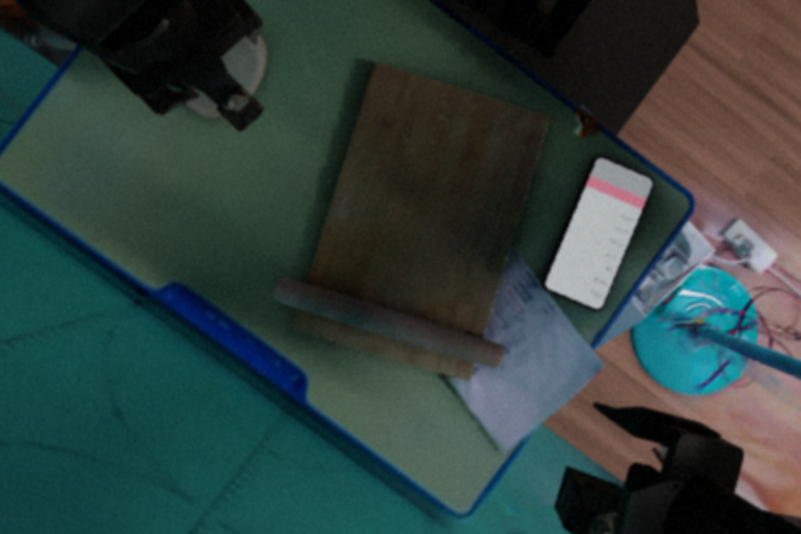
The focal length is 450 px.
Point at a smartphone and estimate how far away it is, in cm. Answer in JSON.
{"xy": [590, 243], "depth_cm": 49.9}
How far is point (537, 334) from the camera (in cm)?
50.3
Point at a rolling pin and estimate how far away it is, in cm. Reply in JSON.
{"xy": [359, 314], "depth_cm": 45.4}
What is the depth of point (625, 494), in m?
0.262
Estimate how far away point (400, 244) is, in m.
0.482
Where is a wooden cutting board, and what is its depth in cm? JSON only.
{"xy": [446, 267], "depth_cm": 48.4}
